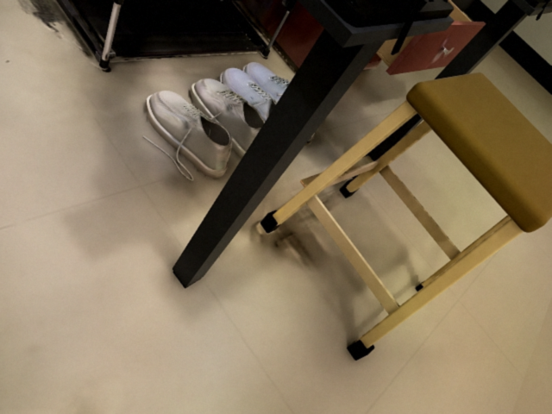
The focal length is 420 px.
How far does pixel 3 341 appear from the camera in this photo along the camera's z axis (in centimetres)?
57.7

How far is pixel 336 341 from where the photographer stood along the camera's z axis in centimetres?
84.1

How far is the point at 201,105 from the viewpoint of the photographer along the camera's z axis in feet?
3.348

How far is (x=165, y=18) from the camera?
116.4 centimetres

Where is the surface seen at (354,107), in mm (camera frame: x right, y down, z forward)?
(264, -337, 1425)

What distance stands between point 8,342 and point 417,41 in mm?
1079

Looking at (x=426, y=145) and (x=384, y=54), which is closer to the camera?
(x=384, y=54)

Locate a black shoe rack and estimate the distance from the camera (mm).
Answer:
(205,34), 1219 mm

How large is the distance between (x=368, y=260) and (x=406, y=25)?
744 mm

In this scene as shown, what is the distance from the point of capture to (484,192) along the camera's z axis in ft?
5.001

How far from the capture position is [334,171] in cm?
76.8

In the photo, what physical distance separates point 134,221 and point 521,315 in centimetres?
108.5

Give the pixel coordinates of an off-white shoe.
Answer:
(182, 121)

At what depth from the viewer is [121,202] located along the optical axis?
0.789 metres

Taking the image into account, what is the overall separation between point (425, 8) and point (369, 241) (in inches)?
29.25

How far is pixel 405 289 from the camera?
1.028 meters

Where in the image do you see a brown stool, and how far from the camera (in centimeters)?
[507, 170], 59.1 centimeters

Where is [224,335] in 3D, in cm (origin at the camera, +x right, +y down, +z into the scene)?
(-9.0, 22.4, 73.6)

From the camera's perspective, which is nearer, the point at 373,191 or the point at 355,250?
the point at 355,250
